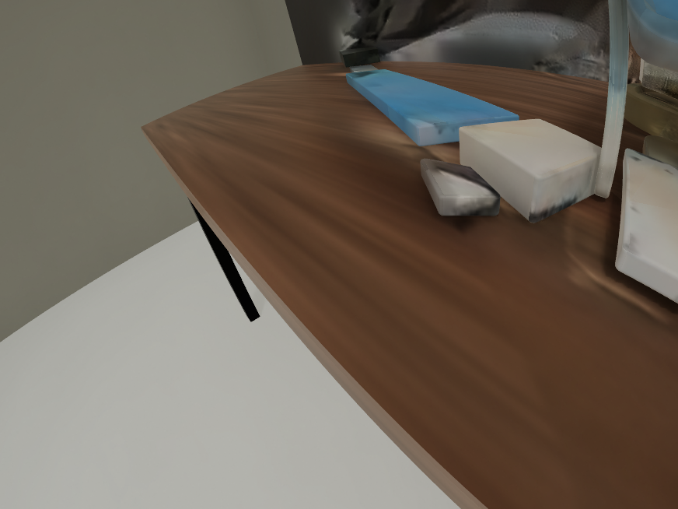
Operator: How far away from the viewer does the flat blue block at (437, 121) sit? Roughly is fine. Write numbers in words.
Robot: Twenty-three centimetres.
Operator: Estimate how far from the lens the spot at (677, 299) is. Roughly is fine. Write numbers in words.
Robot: Eight centimetres.
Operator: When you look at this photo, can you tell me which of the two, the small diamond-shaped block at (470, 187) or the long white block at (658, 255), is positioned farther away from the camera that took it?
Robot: The small diamond-shaped block.
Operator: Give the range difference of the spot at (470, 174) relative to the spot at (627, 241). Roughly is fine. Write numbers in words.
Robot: Seven centimetres.
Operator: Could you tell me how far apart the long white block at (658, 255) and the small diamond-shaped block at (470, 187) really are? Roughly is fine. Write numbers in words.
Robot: Ten centimetres.
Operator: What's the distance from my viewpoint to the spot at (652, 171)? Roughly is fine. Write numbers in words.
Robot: Twelve centimetres.
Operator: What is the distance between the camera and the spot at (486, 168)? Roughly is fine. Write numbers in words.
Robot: Seventeen centimetres.
